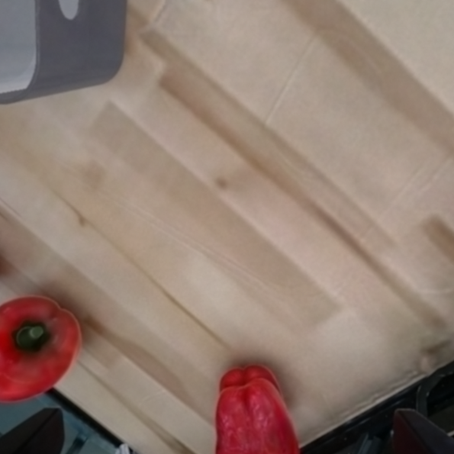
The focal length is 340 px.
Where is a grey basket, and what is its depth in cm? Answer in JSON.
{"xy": [71, 66], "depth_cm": 16.2}
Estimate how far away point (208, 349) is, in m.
0.282
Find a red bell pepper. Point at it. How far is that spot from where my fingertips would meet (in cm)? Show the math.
Where the fingertips would meet: at (228, 428), depth ≈ 8.3 cm
Red bell pepper: at (257, 432), depth ≈ 23.0 cm
Forward = object depth − fingertip depth = 23.0 − 8.3 = 14.7 cm
Right of the fingertips ≈ 1.5 cm
Down from the fingertips ≈ 9.4 cm
Distance = √(forward² + right² + down²) = √(14.7² + 1.5² + 9.4²) = 17.5 cm
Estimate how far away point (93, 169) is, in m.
0.246
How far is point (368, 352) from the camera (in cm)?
25.2
